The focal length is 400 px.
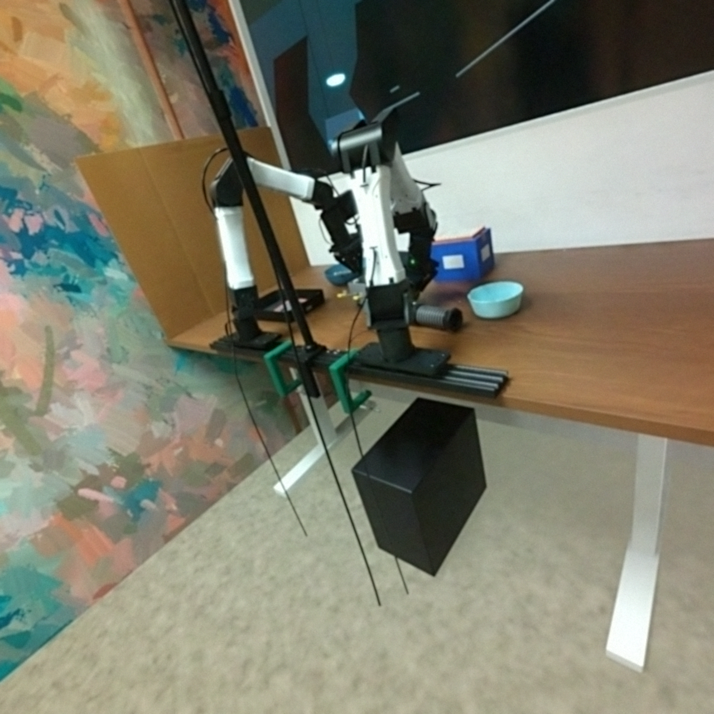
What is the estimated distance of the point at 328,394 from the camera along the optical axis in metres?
2.18

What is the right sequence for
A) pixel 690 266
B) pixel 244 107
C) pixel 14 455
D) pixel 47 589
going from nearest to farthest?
pixel 690 266 → pixel 14 455 → pixel 47 589 → pixel 244 107

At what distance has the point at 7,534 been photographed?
1.24 metres

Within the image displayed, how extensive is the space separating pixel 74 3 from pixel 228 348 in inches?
45.10

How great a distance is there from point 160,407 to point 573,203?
5.132 feet

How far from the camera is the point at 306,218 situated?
183.0 centimetres

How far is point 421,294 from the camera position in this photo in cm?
118.2

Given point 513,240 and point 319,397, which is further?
point 319,397

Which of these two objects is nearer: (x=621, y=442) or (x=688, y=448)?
(x=688, y=448)

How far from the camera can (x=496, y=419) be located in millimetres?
1732

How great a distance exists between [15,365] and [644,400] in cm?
157.4

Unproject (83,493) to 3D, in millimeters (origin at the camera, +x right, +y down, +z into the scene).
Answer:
(-944, 471, 1380)

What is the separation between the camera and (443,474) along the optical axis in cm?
117.6

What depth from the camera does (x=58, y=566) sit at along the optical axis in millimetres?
1352

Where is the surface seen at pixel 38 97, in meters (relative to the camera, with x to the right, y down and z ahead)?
(-0.933, -0.760, 1.170)

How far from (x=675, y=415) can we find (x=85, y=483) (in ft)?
5.39

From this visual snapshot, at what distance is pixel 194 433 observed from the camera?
1.65 meters
